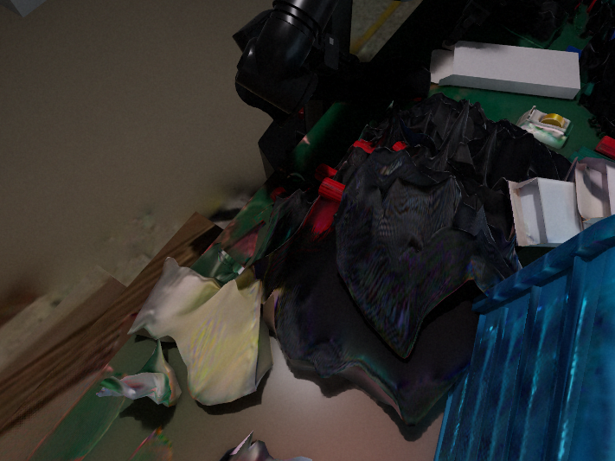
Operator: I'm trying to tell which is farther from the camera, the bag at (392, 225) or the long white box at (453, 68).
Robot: The long white box is further away.
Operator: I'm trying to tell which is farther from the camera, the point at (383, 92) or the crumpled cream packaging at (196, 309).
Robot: The point at (383, 92) is further away.
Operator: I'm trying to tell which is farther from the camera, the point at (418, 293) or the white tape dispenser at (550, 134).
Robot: The white tape dispenser at (550, 134) is further away.
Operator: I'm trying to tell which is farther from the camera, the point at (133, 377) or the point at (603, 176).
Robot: The point at (603, 176) is further away.
